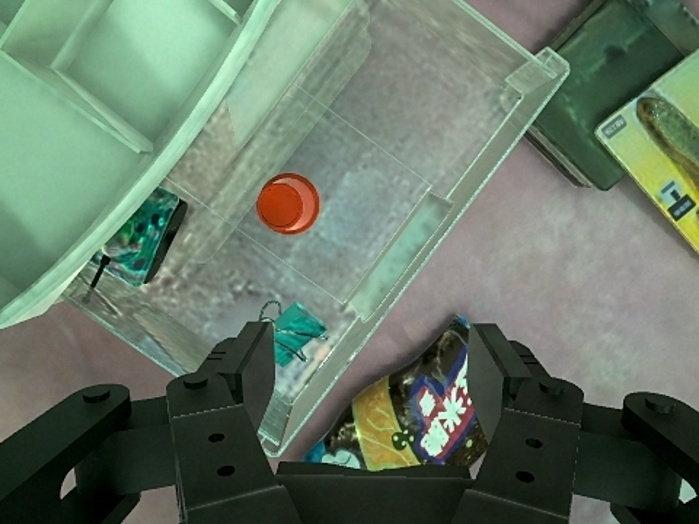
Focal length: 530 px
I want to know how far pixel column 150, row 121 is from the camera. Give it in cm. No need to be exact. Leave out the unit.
21
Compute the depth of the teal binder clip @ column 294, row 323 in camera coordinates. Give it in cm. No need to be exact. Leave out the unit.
26
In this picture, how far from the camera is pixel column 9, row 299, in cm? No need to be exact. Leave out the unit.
21
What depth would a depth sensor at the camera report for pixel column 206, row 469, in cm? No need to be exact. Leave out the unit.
7
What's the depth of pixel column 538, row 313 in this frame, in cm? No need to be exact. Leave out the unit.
40
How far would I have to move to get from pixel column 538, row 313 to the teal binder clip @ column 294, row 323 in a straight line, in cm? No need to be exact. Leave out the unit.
22
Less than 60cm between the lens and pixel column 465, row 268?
yep
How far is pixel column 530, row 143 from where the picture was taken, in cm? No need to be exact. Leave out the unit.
38
